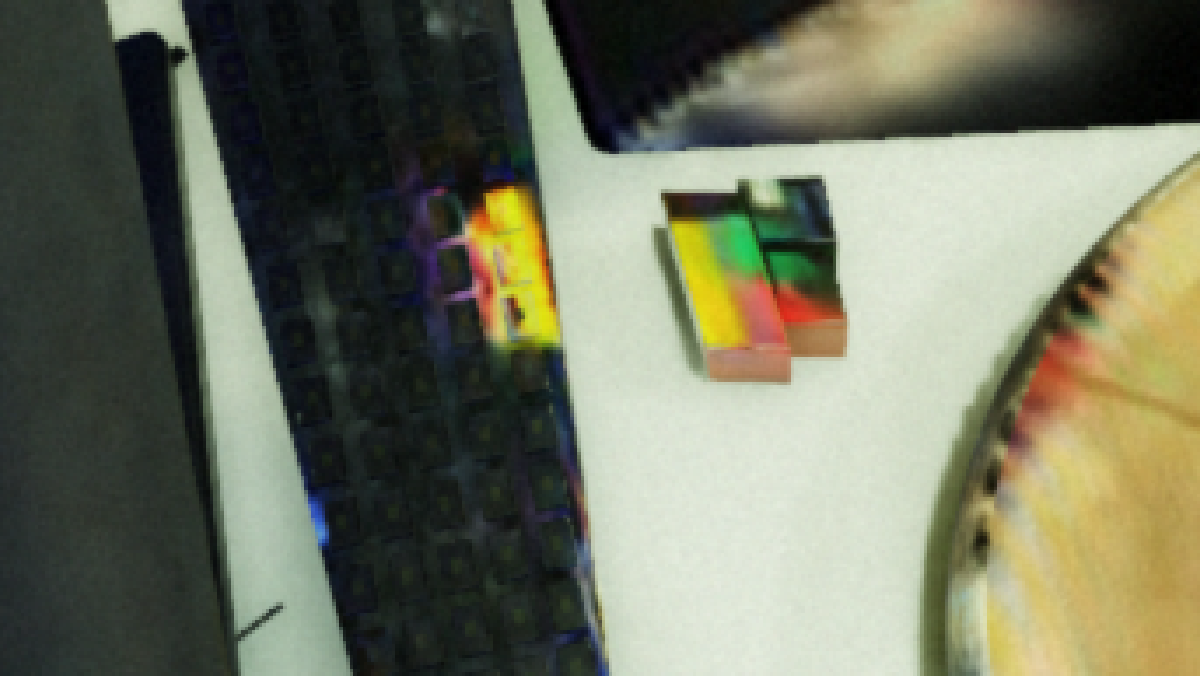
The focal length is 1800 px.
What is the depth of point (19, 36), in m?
0.471
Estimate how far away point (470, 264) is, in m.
0.576
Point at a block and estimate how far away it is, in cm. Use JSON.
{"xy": [809, 292], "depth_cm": 54.6}
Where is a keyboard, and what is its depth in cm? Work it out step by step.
Location: (449, 418)
Opposite edges: (297, 455), (572, 414)
Size in pixels = sqrt((572 - 297)^2 + (455 - 414)^2) = 278 px
Real size: about 8.6 cm
Distance from the camera = focal length * real size / size in pixels = 1800 * 8.6 / 278 = 55.7 cm
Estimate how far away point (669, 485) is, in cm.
56.1
